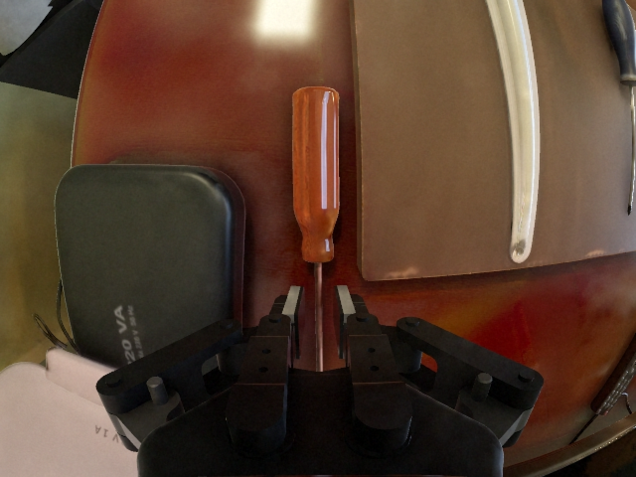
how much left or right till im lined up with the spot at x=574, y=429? right 0.317 m
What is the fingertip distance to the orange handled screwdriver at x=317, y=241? ~0.034 m
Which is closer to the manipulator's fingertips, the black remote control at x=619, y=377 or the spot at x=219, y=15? the spot at x=219, y=15
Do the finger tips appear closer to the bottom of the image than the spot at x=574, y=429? no
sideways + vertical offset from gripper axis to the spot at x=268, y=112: left 0.028 m and up 0.102 m
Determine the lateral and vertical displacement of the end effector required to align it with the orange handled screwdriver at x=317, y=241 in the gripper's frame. left 0.001 m and up 0.033 m
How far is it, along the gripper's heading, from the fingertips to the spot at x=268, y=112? ~0.025 m
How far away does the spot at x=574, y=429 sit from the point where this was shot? ~0.213 m
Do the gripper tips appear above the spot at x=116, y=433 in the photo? yes
